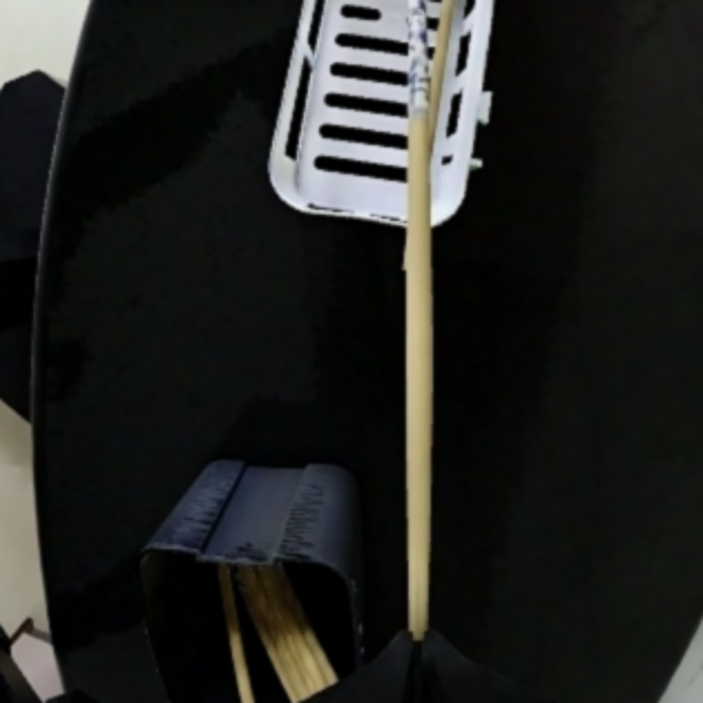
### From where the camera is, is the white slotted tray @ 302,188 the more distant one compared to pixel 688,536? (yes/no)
no

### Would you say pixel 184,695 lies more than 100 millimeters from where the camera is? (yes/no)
yes

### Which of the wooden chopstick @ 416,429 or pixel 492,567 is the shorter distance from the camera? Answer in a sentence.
The wooden chopstick @ 416,429 is closer.

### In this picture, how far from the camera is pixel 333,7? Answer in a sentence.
It's roughly 299 millimeters from the lens.

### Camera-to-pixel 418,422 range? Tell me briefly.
Somewhere near 151 millimeters.

